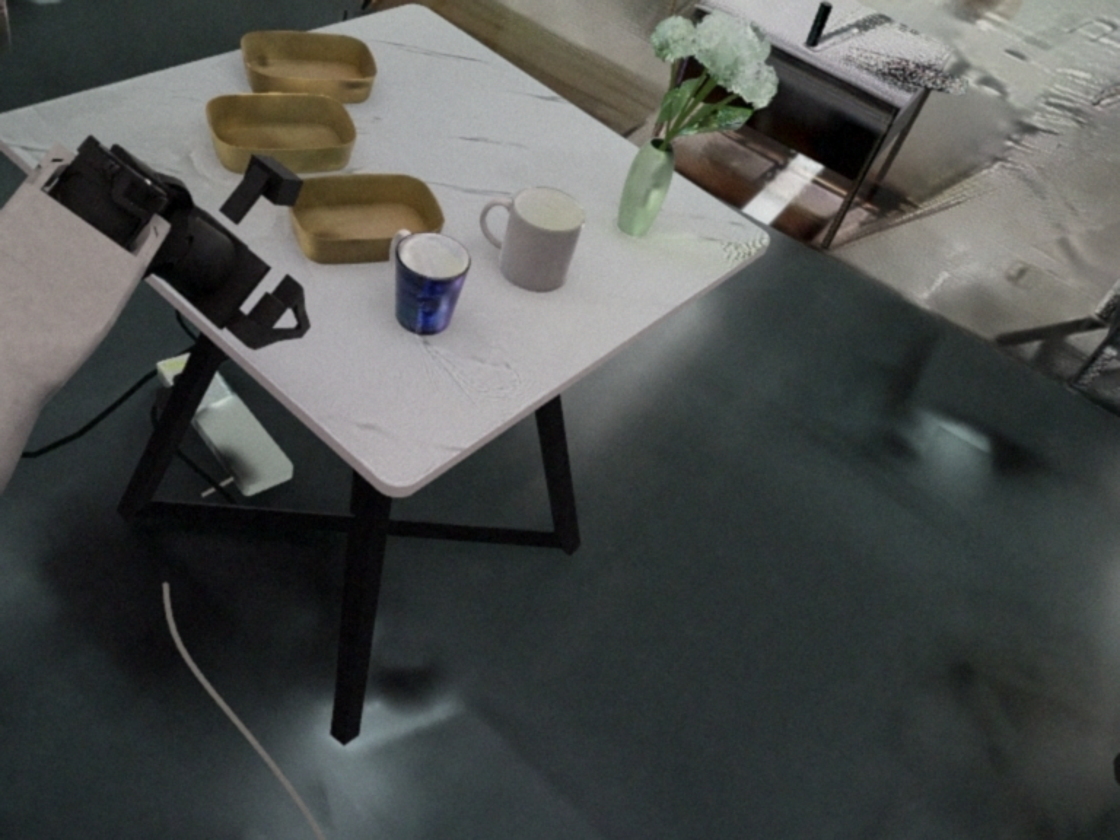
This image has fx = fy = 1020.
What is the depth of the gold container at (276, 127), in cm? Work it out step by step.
Actual size: about 17.6 cm
Opposite edges: (210, 134), (357, 134)
Size in the image = 357 - 210 = 147 px
Distance = focal length * actual size / size in the image = 1020 * 17.6 / 147 = 122.1 cm
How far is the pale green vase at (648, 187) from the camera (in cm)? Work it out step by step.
Actual size: about 5.4 cm
Opposite edges: (625, 180), (666, 193)
Size in the image = sqrt((666 - 625)^2 + (193 - 180)^2) = 43 px
Distance = focal length * actual size / size in the image = 1020 * 5.4 / 43 = 128.1 cm
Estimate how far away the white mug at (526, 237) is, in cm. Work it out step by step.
Actual size: about 11.8 cm
Opposite edges: (512, 284), (542, 186)
Size in the image = sqrt((542 - 512)^2 + (284 - 186)^2) = 102 px
Distance = focal length * actual size / size in the image = 1020 * 11.8 / 102 = 118.0 cm
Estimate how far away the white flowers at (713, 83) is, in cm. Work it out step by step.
Actual size: about 12.7 cm
Opposite edges: (704, 17), (720, 130)
Size in the image = sqrt((720 - 704)^2 + (130 - 17)^2) = 114 px
Distance = focal length * actual size / size in the image = 1020 * 12.7 / 114 = 113.6 cm
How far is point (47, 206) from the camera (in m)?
0.667
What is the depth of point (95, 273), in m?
0.673
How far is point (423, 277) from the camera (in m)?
1.032
